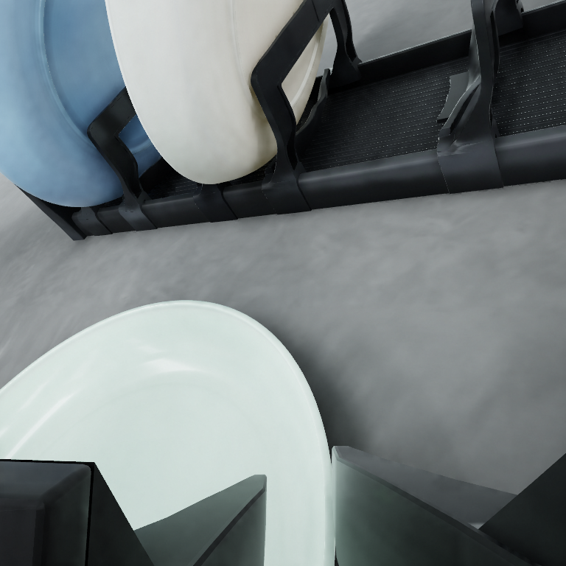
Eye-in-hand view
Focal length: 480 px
does the point at (39, 126) fall within 0.3 m of gripper tips
Format: JSON
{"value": true}
does the point at (497, 448) fall within 0.03 m of gripper tips
Format: JSON
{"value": false}
does the point at (23, 230) fall within 0.2 m of gripper tips
Format: JSON
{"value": false}
